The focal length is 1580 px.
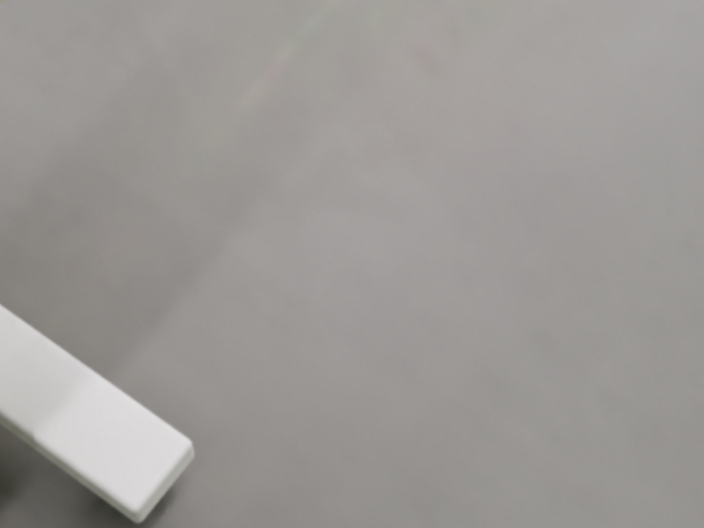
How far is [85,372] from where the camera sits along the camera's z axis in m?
0.977

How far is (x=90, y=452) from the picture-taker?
37.58 inches

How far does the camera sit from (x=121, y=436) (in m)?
0.960

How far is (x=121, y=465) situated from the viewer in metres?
0.952

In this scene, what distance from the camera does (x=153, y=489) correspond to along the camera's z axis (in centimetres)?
94.7

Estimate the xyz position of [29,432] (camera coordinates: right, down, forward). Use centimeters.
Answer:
(-19.8, 10.3, 96.0)

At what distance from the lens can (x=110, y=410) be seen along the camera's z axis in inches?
38.06

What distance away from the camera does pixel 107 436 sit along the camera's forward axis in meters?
0.960

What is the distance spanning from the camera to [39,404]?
0.967m

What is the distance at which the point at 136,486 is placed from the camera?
37.25 inches
